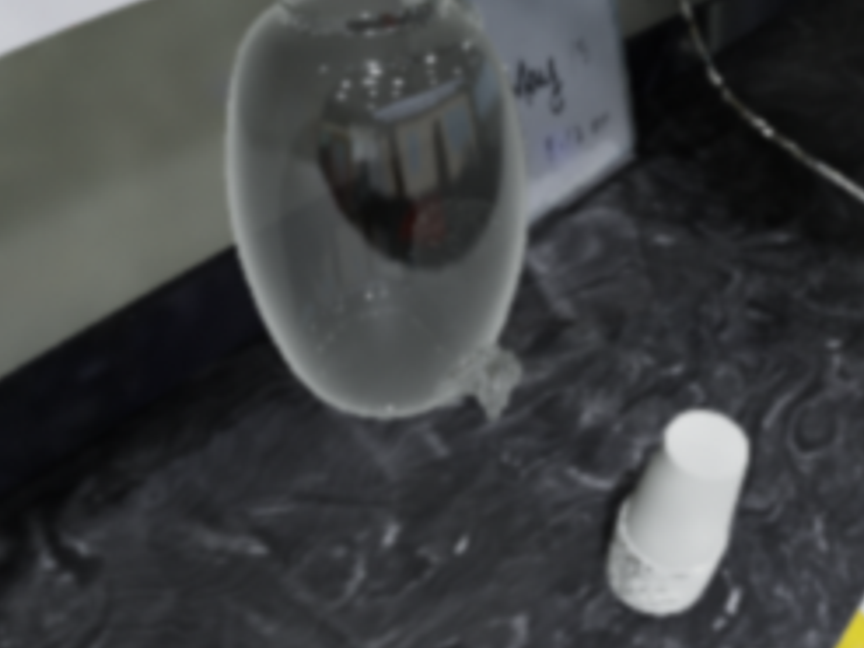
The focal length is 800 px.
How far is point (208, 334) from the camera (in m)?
0.753
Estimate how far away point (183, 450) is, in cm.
69.4
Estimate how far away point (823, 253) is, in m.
0.803
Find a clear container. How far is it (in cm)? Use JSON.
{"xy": [418, 225], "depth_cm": 51.9}
